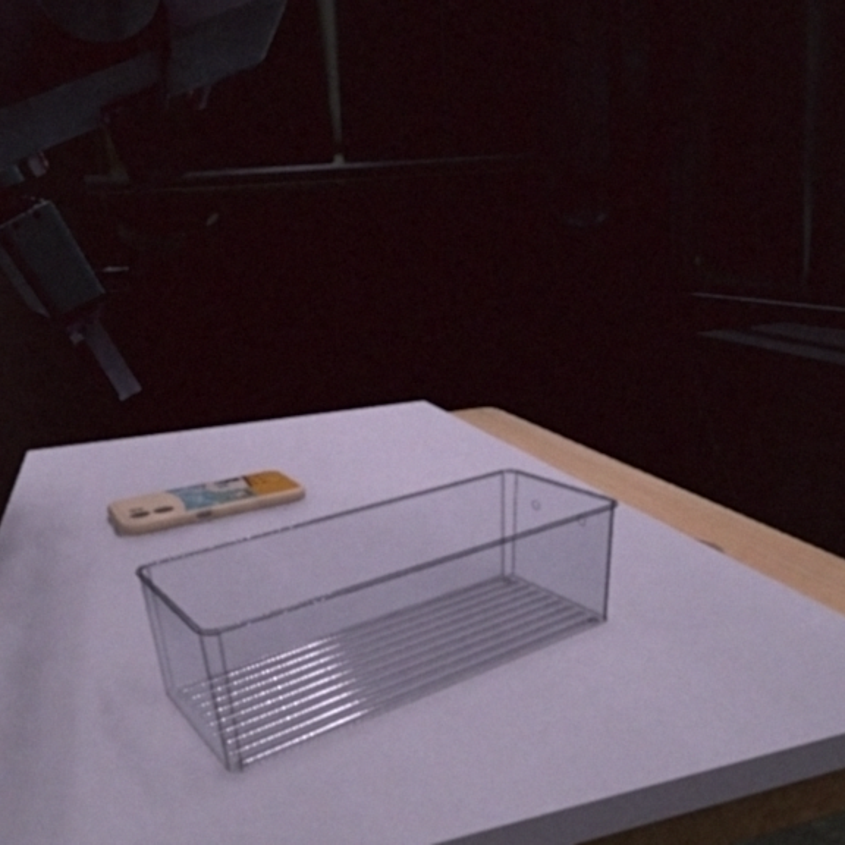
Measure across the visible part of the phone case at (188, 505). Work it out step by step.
Real span ≈ 16.6 cm
Edges: (113, 521), (300, 483)
Span in pixels = √((300 - 113)² + (521 - 483)²) = 191 px
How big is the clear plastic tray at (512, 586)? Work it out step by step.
Real span ≈ 25.3 cm
Edges: (161, 676), (609, 558)
Span in pixels = √((609 - 161)² + (676 - 558)²) = 463 px
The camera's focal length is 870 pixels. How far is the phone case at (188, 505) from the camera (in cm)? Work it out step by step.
Depth = focal length · real span / span in pixels = 870 · 16.6 / 191 = 75.6 cm
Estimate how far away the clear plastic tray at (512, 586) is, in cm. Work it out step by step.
Depth = focal length · real span / span in pixels = 870 · 25.3 / 463 = 47.5 cm
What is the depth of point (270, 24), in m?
0.380
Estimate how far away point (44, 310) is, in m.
0.641
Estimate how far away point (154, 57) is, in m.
0.355
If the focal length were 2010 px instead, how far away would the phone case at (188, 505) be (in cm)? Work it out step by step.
Depth = focal length · real span / span in pixels = 2010 · 16.6 / 191 = 174.7 cm
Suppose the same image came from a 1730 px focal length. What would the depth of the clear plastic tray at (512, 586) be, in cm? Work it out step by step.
Depth = focal length · real span / span in pixels = 1730 · 25.3 / 463 = 94.5 cm
